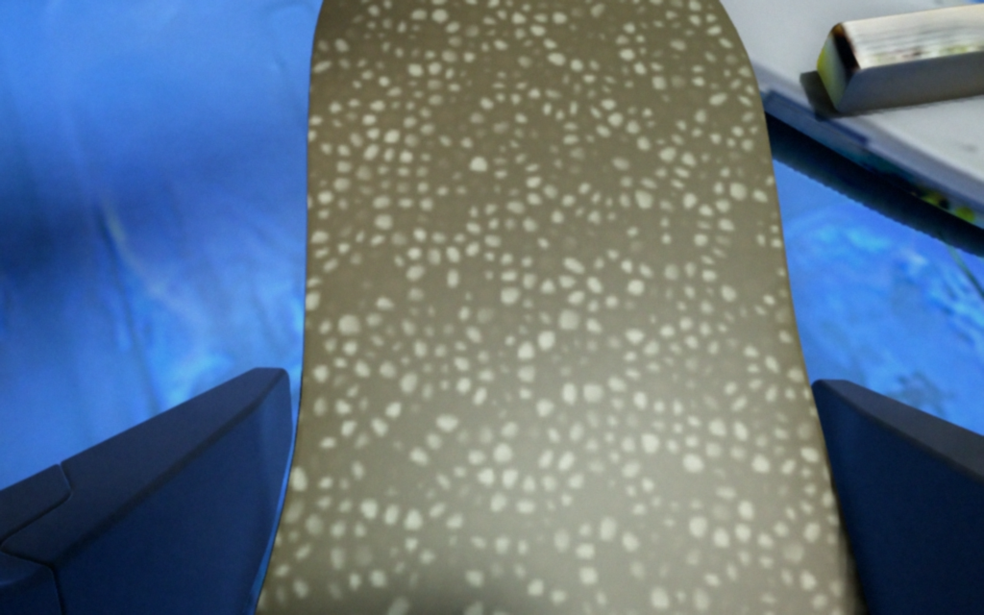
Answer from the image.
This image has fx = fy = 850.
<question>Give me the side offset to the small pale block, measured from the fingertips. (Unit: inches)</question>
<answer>right by 2.8 inches</answer>
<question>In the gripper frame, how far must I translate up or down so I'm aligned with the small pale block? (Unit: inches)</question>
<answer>up by 1.6 inches</answer>
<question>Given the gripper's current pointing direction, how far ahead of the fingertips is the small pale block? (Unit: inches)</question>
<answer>2.1 inches</answer>
